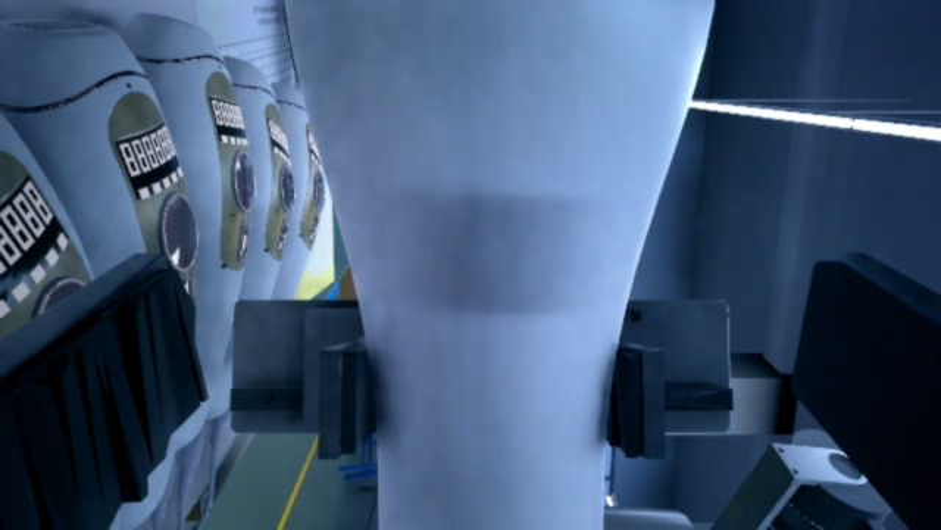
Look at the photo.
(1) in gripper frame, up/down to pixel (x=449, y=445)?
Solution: Down 0.035 meters.
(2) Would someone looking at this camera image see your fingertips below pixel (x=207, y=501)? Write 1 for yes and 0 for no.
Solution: 0.
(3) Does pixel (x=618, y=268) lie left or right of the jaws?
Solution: Right.
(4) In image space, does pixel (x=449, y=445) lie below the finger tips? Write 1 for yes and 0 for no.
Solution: 1.
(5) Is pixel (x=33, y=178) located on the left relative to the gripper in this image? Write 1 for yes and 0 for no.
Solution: 1
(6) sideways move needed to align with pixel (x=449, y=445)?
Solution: Left 0.008 meters.
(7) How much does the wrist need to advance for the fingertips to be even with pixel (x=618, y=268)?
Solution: 0.033 meters.
